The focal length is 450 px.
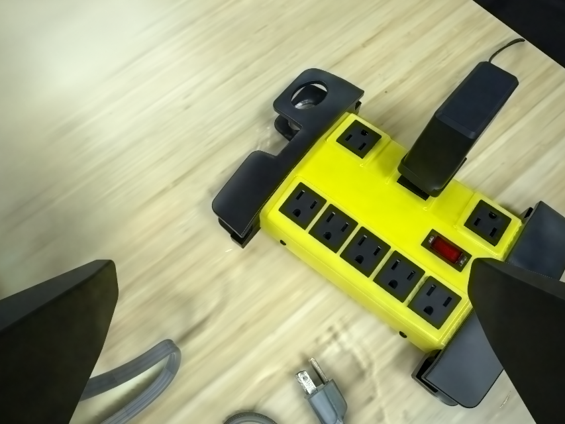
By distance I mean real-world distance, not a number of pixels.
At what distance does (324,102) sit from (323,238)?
117 millimetres

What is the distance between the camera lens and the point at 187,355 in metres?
0.343

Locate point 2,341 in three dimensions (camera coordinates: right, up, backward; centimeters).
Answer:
(-4.2, -1.9, -6.7)

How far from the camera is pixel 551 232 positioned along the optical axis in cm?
33.2

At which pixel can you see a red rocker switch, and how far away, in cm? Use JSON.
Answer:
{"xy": [446, 252], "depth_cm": 32.2}

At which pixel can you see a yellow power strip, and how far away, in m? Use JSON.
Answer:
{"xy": [380, 212], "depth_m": 0.335}

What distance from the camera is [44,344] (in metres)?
0.077

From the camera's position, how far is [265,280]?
36.3 cm

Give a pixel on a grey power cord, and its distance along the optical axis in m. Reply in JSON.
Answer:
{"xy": [166, 376], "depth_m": 0.319}

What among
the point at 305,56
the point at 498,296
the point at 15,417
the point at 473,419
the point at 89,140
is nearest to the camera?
the point at 15,417

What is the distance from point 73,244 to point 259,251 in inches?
6.21

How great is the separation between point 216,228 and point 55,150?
0.171m

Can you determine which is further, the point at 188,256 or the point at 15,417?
the point at 188,256

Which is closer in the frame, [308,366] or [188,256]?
[308,366]

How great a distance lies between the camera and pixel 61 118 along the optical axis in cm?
42.0

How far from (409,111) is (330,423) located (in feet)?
0.890

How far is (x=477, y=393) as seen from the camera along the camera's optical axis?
0.297 m

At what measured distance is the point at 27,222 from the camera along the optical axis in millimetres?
384

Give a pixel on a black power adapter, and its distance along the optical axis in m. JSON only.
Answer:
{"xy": [452, 138], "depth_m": 0.284}

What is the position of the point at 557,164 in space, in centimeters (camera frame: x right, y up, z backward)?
(23.5, 4.1, -39.4)

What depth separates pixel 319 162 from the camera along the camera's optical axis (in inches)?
13.79
